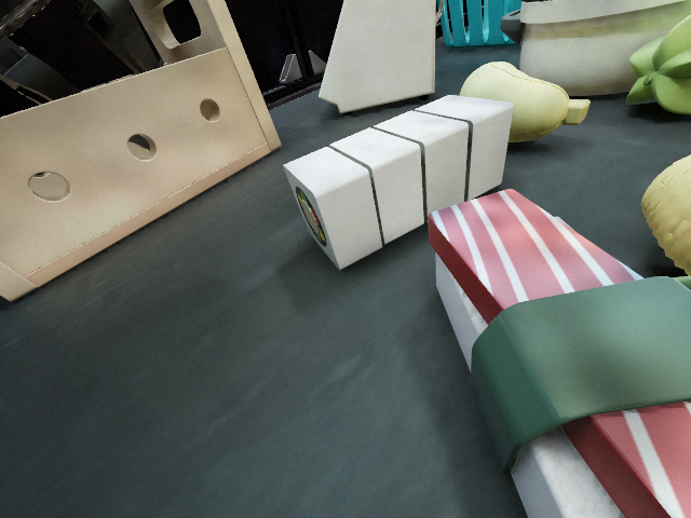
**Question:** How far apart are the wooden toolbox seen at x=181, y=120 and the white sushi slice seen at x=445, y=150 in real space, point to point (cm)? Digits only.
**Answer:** 18.1

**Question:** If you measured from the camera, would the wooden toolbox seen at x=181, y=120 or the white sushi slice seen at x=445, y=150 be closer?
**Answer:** white sushi slice

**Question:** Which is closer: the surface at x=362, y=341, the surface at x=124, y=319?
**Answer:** surface at x=362, y=341

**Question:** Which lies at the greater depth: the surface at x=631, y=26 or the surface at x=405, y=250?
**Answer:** surface at x=631, y=26

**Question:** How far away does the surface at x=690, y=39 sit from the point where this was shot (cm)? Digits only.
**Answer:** 12.8

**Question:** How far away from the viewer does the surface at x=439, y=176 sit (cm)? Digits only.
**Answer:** 11.5

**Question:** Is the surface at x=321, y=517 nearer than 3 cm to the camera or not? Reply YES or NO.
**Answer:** NO

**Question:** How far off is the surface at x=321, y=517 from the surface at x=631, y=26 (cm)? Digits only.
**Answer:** 26.4

